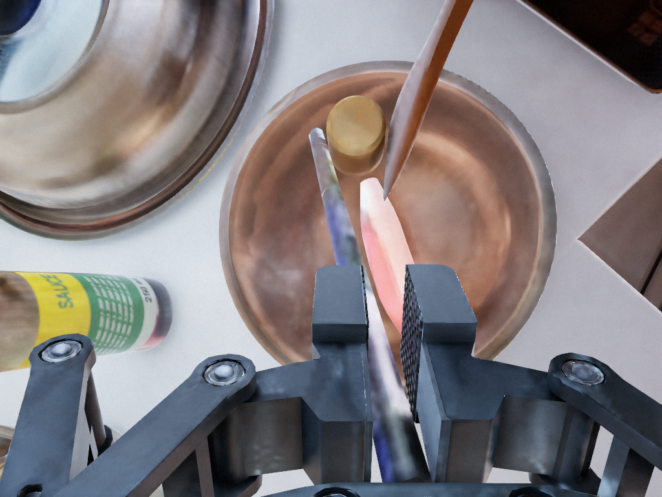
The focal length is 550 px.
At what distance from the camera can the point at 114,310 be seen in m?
0.373

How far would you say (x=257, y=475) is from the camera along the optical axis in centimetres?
7.2

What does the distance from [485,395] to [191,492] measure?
0.118ft

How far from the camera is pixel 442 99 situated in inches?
13.49

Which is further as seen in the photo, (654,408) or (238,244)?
(238,244)

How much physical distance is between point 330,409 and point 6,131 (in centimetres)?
43.9

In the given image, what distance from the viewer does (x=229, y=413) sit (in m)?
0.063

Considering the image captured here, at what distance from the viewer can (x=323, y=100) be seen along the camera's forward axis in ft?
1.186

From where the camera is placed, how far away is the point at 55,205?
1.493 ft

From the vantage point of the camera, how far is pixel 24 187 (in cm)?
43.2

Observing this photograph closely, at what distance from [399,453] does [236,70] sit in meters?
0.407

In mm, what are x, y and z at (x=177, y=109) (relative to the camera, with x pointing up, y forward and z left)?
(104, 413, 115)

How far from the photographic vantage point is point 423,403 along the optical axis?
0.076 meters

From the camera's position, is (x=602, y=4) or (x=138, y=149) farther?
(x=138, y=149)

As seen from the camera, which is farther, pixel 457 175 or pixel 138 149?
pixel 138 149

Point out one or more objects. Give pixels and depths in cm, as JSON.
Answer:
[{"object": "brown spatula", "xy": [448, 27], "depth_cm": 20.1}]

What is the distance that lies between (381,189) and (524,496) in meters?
0.339

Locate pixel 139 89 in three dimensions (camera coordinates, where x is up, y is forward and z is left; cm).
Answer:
(11.4, 39.8, 13.8)
